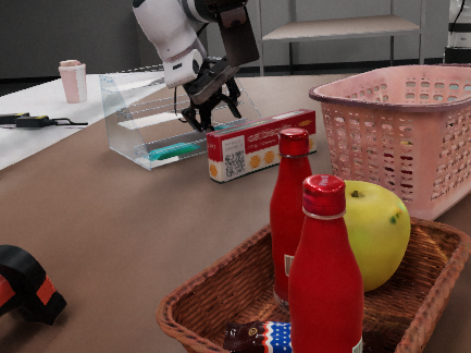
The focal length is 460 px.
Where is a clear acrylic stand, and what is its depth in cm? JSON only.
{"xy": [116, 109], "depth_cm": 100.2}
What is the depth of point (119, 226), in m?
0.70
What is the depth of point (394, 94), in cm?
80.2
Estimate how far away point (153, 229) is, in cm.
67.5
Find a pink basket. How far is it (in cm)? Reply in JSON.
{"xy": [436, 187], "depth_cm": 58.7}
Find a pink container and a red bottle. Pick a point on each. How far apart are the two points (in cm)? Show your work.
Pink container: at (74, 94), depth: about 170.8 cm
Red bottle: at (313, 287), depth: about 30.5 cm
Offset across the image: about 56.9 cm
Depth offset = 170.8 - 30.5 = 140.3 cm
Straight-line distance = sqrt(offset across the image^2 + depth offset^2) = sqrt(56.9^2 + 140.3^2) = 151.4 cm
